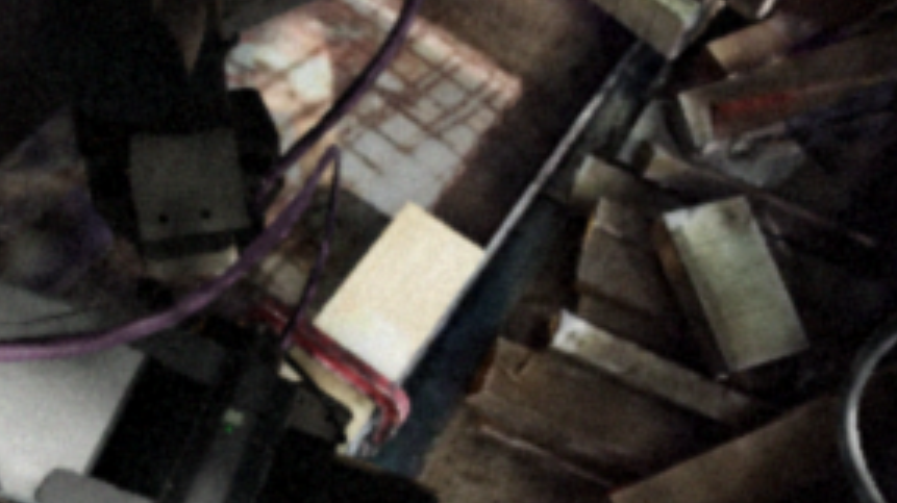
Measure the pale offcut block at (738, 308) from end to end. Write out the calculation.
Actual span ≈ 13.3 cm
Edges: (693, 206), (763, 365)
Span in pixels = √((763 - 693)² + (365 - 206)²) = 174 px
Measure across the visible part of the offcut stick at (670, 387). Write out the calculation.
Actual span ≈ 16.3 cm
Edges: (550, 329), (752, 427)
Span in pixels = √((752 - 550)² + (427 - 329)²) = 225 px
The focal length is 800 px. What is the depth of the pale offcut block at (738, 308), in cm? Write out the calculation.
Distance from the camera = focal length · actual span / span in pixels = 800 · 13.3 / 174 = 61.1 cm
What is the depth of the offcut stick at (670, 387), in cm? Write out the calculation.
Distance from the camera = focal length · actual span / span in pixels = 800 · 16.3 / 225 = 58.0 cm
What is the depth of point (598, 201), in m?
0.64
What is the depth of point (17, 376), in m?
0.23
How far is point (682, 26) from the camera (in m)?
0.68
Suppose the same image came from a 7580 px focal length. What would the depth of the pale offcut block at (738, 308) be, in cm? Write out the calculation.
Distance from the camera = focal length · actual span / span in pixels = 7580 · 13.3 / 174 = 579.4 cm
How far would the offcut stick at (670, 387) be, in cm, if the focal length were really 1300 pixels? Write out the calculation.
Distance from the camera = focal length · actual span / span in pixels = 1300 · 16.3 / 225 = 94.2 cm
